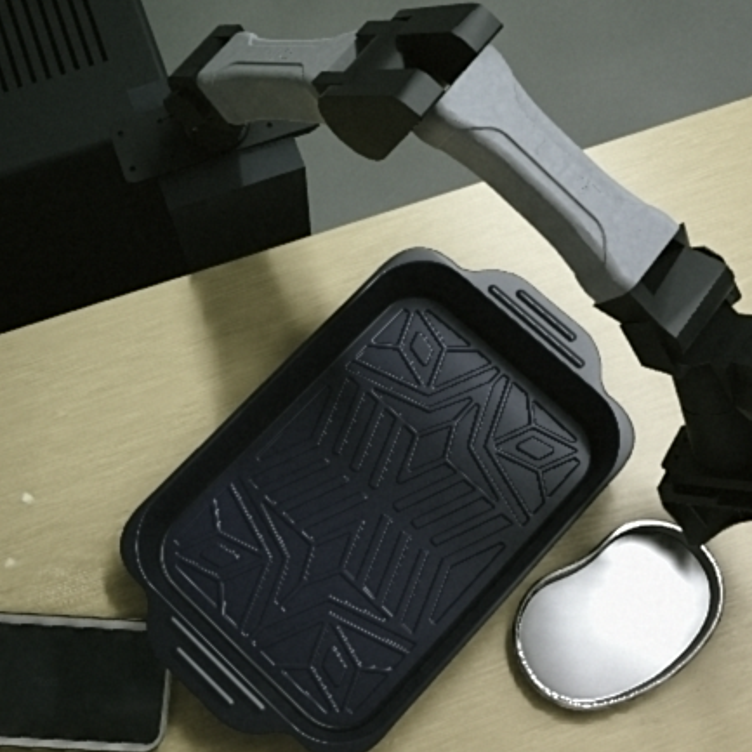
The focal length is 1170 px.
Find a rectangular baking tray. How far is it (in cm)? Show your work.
Location: (65, 659)
Opposite edges: (34, 749), (41, 613)
Apparent size = sqrt((41 - 34)^2 + (749 - 613)^2) = 136 px
Physical size ≈ 11.2 cm
Depth = focal length * physical size / apparent size = 1170 * 11.2 / 136 = 96.4 cm
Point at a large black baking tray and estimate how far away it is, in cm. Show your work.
Location: (485, 428)
Opposite edges: (191, 691), (567, 315)
Apparent size = sqrt((567 - 191)^2 + (691 - 315)^2) = 532 px
Physical size ≈ 45.7 cm
Depth = focal length * physical size / apparent size = 1170 * 45.7 / 532 = 100.5 cm
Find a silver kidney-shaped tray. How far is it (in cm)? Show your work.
Location: (610, 641)
Opposite edges: (528, 679), (714, 557)
Apparent size = sqrt((714 - 528)^2 + (679 - 557)^2) = 222 px
Physical size ≈ 19.6 cm
Depth = focal length * physical size / apparent size = 1170 * 19.6 / 222 = 103.3 cm
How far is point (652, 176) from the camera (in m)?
1.15
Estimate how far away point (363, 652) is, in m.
1.01
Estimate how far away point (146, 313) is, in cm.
109.7
